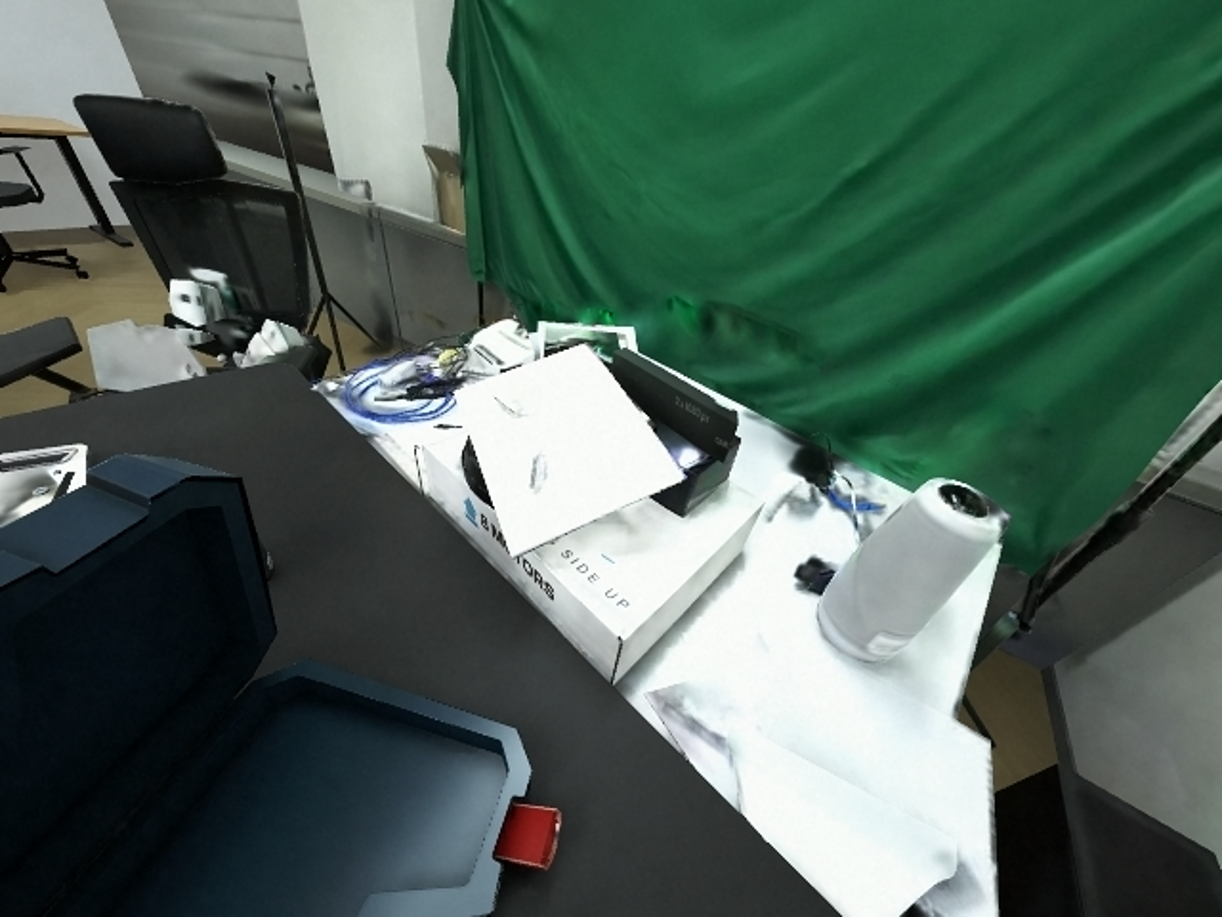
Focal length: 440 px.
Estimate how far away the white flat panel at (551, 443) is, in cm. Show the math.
Physical size ≈ 21.3 cm
Edges: (483, 475), (633, 406)
Size in pixels = √((633 − 483)² + (475 − 406)²) = 165 px
Distance from the camera = focal length × physical size / size in pixels = 440 × 21.3 / 165 = 56.8 cm
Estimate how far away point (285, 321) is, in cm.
147.2
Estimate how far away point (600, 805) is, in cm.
40.6
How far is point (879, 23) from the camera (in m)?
0.749
